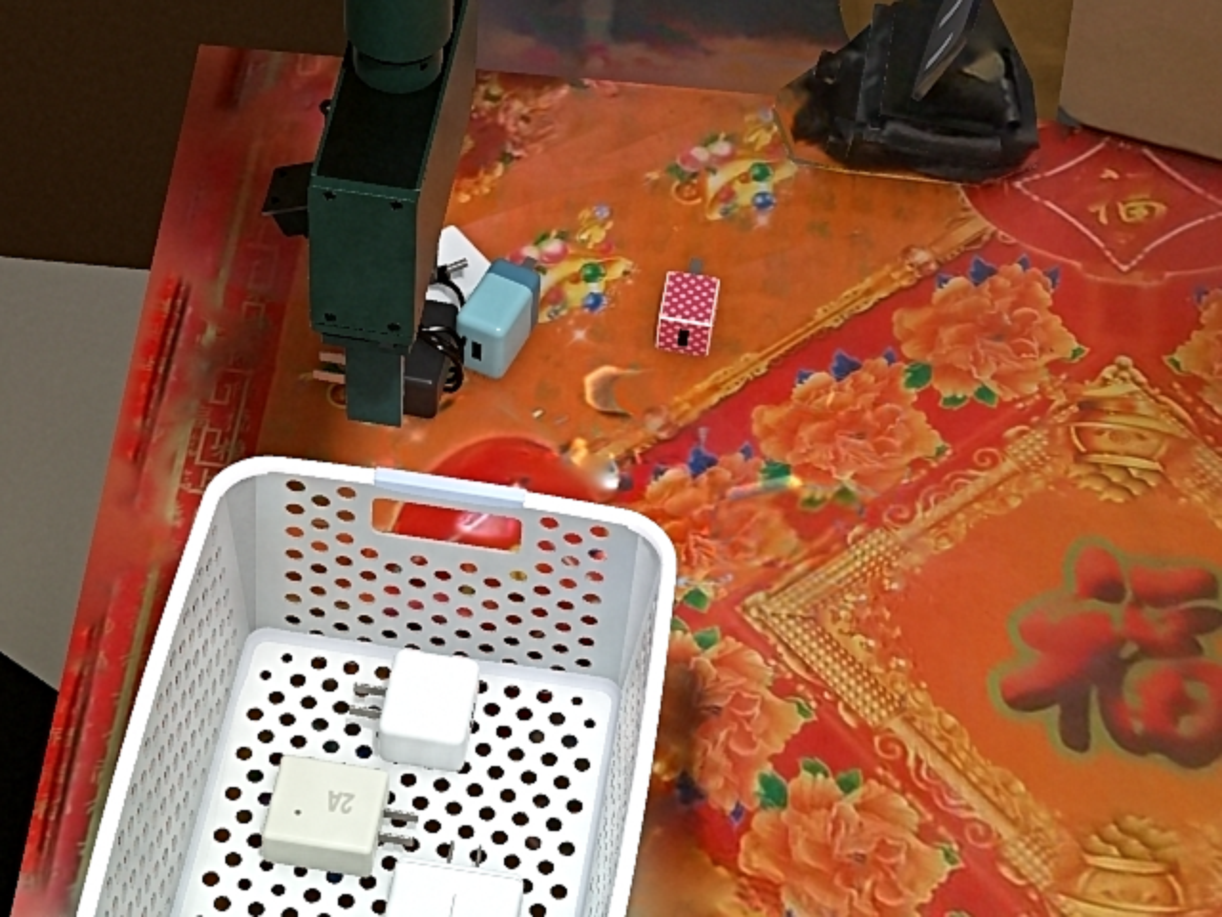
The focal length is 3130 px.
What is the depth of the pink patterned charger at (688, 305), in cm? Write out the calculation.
Real span: about 2.7 cm
Edge pixels: (662, 301), (715, 310)
Span in pixels = sqrt((715 - 662)^2 + (310 - 301)^2) = 54 px
Depth = focal length * real span / span in pixels = 3130 * 2.7 / 54 = 156.5 cm
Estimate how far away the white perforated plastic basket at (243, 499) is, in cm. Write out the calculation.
Real span: about 21.8 cm
Edge pixels: (141, 680), (654, 748)
Span in pixels = sqrt((654 - 141)^2 + (748 - 680)^2) = 517 px
Depth = focal length * real span / span in pixels = 3130 * 21.8 / 517 = 132.0 cm
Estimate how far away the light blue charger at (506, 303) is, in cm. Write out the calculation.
Real span: about 6.9 cm
Edge pixels: (465, 367), (535, 259)
Span in pixels = sqrt((535 - 465)^2 + (367 - 259)^2) = 129 px
Depth = focal length * real span / span in pixels = 3130 * 6.9 / 129 = 167.4 cm
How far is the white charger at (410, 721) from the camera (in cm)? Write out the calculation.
Real span: about 5.2 cm
Edge pixels: (404, 763), (421, 651)
Span in pixels = sqrt((421 - 404)^2 + (763 - 651)^2) = 113 px
Depth = focal length * real span / span in pixels = 3130 * 5.2 / 113 = 144.0 cm
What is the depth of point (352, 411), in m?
1.376
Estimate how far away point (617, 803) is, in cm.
135.8
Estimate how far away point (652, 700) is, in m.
1.327
